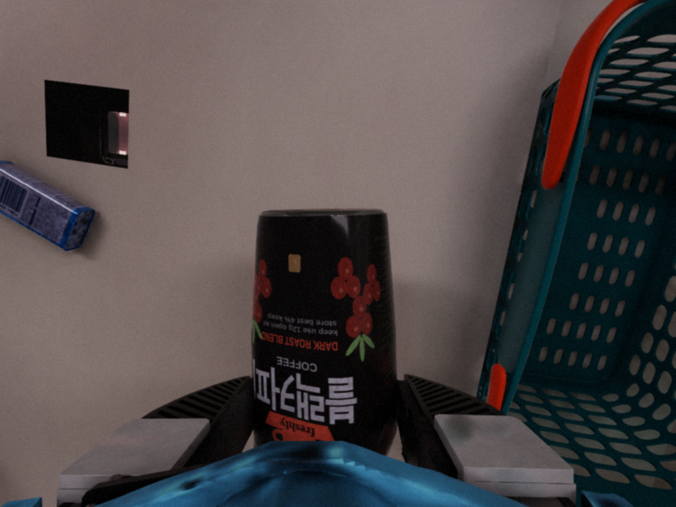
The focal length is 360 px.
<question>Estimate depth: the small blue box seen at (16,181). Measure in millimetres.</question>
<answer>282</answer>
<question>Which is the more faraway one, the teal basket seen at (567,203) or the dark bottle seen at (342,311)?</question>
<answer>teal basket</answer>
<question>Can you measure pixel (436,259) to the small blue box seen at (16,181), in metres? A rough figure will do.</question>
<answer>0.34</answer>
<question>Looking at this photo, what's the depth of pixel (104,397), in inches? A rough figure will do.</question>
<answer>13</answer>
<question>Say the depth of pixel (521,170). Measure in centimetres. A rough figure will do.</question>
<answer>27</answer>
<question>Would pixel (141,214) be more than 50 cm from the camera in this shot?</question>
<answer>Nope</answer>
